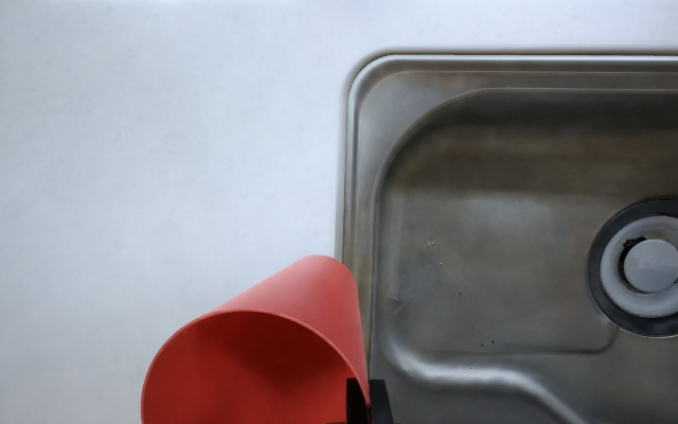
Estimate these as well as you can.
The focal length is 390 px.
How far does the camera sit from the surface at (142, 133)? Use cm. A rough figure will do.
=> Approx. 35 cm.
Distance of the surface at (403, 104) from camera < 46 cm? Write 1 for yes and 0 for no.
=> 1
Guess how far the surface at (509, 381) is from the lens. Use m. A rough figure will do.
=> Approx. 0.54 m.
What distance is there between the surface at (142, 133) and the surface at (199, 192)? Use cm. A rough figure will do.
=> Approx. 7 cm.
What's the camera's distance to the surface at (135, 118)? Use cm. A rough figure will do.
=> Approx. 35 cm.
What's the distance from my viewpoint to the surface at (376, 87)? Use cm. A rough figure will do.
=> Approx. 34 cm.
